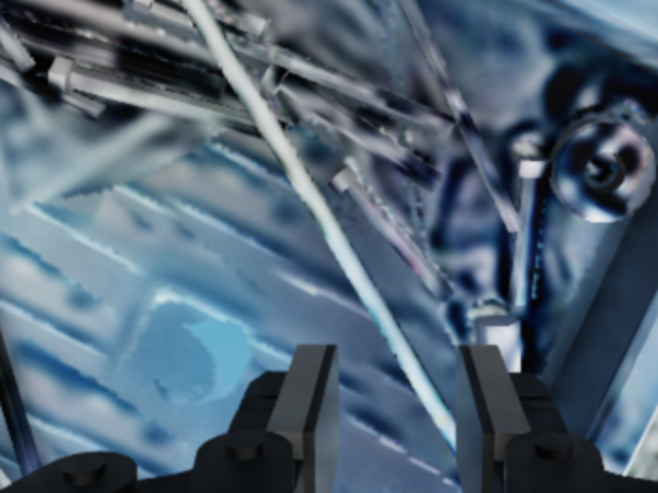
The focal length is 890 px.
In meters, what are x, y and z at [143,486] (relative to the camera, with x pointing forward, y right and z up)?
(0.116, -0.023, -0.030)

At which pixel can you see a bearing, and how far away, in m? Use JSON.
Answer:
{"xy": [566, 165], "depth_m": 0.210}

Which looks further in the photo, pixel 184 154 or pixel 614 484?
pixel 184 154

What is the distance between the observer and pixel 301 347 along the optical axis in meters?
0.15

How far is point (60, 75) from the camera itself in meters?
0.22

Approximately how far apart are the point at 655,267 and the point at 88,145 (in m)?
0.14

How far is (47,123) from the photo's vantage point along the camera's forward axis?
0.23 m

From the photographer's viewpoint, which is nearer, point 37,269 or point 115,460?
point 115,460

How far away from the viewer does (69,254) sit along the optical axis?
236mm

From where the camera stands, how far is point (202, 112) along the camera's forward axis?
0.719ft

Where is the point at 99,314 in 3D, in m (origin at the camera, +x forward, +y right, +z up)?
(0.238, -0.059, -0.017)

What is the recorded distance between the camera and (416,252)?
0.22 meters

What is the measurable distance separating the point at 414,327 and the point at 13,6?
12.7 centimetres

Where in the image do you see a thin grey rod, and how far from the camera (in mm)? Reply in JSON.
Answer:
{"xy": [397, 101], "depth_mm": 214}

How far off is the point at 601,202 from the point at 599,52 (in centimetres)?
3.7

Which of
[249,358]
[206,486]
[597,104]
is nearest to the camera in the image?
[206,486]

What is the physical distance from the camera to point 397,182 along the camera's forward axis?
8.81 inches

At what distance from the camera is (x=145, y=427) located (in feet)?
0.80

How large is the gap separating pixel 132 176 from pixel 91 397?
6.1 centimetres
